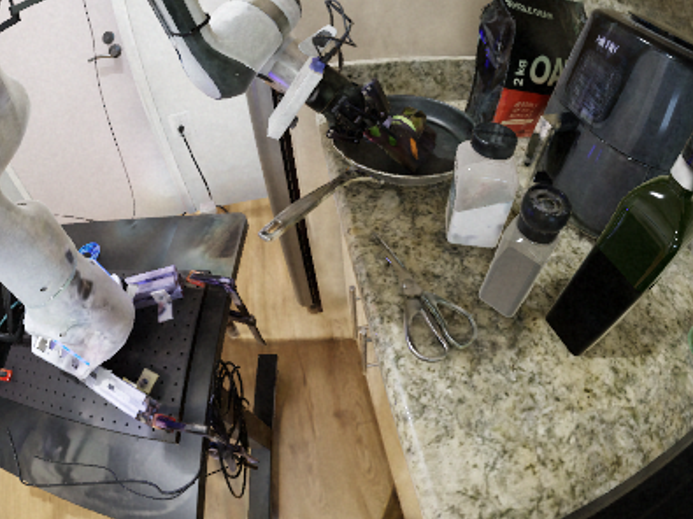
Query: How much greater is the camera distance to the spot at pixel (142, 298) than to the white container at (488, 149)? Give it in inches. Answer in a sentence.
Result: The camera's distance to the spot at pixel (142, 298) is greater than its distance to the white container at (488, 149) by 7.6 inches.
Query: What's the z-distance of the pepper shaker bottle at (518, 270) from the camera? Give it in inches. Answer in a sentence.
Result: The depth of the pepper shaker bottle at (518, 270) is 14.2 inches.
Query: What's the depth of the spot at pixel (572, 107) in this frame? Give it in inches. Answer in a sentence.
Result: In camera coordinates, the spot at pixel (572, 107) has a depth of 16.4 inches.
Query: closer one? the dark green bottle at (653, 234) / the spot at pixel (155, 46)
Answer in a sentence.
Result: Of the two, the dark green bottle at (653, 234) and the spot at pixel (155, 46), the one nearest the camera is the dark green bottle at (653, 234).
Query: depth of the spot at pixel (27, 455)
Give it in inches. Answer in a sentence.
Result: Looking through the camera, the spot at pixel (27, 455) is about 16.0 inches away.
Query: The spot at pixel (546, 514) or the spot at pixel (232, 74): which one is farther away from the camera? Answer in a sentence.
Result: Of the spot at pixel (546, 514) and the spot at pixel (232, 74), the one with the larger depth is the spot at pixel (232, 74).
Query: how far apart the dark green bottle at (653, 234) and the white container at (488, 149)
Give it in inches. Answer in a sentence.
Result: The dark green bottle at (653, 234) and the white container at (488, 149) are 8.2 inches apart.
